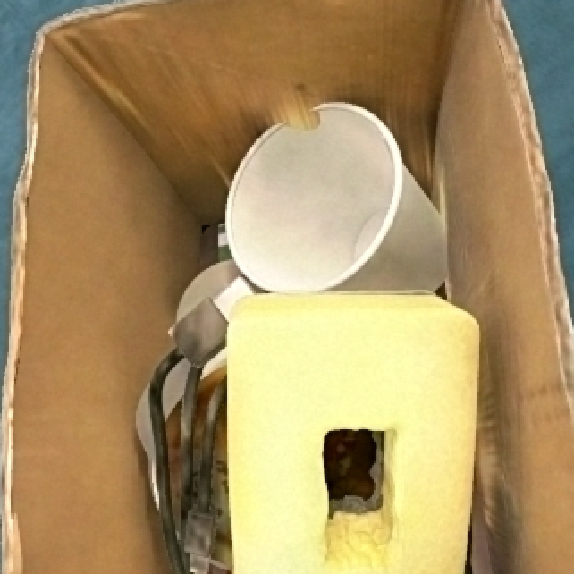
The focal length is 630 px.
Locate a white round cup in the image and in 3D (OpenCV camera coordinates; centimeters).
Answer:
(331,210), at (2.0, -3.5, 28.9)

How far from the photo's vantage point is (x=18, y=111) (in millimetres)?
387

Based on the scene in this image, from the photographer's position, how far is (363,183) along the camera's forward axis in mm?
284

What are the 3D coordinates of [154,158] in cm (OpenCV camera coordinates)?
(-5.7, -5.5, 27.0)

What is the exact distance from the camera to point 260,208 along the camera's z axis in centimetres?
26.2

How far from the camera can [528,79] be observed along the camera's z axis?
0.330 m

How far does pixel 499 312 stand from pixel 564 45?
21.5 centimetres

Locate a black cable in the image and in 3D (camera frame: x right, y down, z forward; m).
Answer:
[201,324], at (-0.027, 0.012, 0.198)

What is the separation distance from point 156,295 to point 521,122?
0.158 meters

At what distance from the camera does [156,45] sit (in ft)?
0.673

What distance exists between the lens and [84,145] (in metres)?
0.212

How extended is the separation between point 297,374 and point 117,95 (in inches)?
5.00

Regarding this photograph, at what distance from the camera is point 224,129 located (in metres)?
0.251

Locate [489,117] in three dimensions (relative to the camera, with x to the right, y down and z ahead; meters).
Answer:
(0.056, -0.047, 0.179)

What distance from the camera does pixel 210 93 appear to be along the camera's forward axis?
0.228 m
